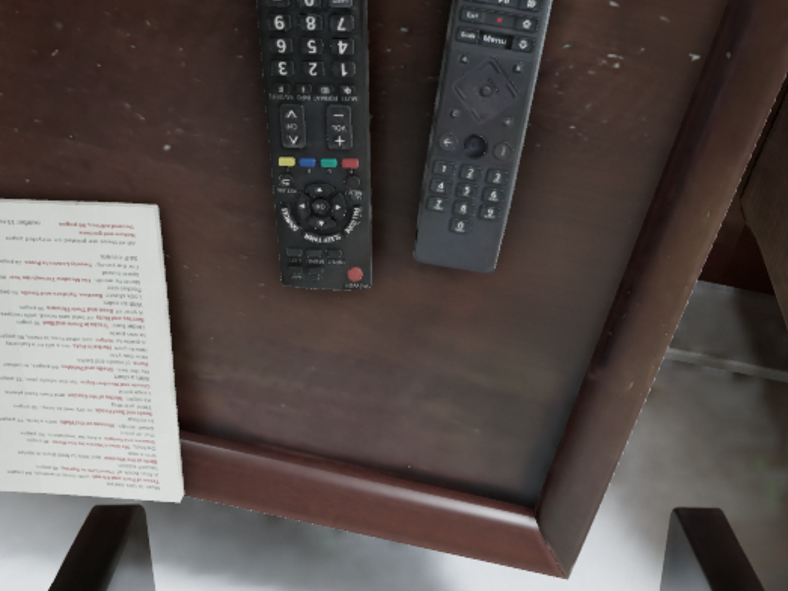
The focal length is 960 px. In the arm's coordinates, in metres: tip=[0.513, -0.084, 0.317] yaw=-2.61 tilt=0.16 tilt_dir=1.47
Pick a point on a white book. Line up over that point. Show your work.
White book: pixel (88, 303)
Going straight down, the gripper lands at: (472, 5)
Gap right in the picture ≈ -0.213 m
Gap up in the picture ≈ -0.168 m
Picture right, in the arm's axes = (cos(yaw), sin(yaw)) = (cos(-2.61), sin(-2.61)) = (-0.862, -0.507)
Picture up, in the arm's axes = (-sin(yaw), cos(yaw)) = (0.507, -0.862)
Move = gap right * picture right + gap up * picture up = -0.213 * (-0.862, -0.507) + (-0.168) * (0.507, -0.862) = (0.098, 0.253) m
New position = tip + move = (0.513, -0.084) + (0.098, 0.253) = (0.611, 0.169) m
Distance to move = sqrt(0.098^2 + 0.253^2) = 0.271 m
Lined up before moving (within 0.02 m)? 0.271 >= 0.02, so no
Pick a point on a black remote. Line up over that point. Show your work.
Black remote: pixel (324, 5)
Going straight down, the gripper lands at: (472, 5)
Gap right in the picture ≈ -0.067 m
Gap up in the picture ≈ 0.000 m
Picture right, in the arm's axes = (cos(yaw), sin(yaw)) = (cos(-2.61), sin(-2.61)) = (-0.862, -0.507)
Picture up, in the arm's axes = (-sin(yaw), cos(yaw)) = (0.507, -0.862)
Move = gap right * picture right + gap up * picture up = -0.067 * (-0.862, -0.507) + 0.000 * (0.507, -0.862) = (0.058, 0.034) m
New position = tip + move = (0.513, -0.084) + (0.058, 0.034) = (0.571, -0.050) m
Distance to move = sqrt(0.058^2 + 0.034^2) = 0.067 m
Lined up before moving (within 0.02 m)? 0.067 >= 0.02, so no
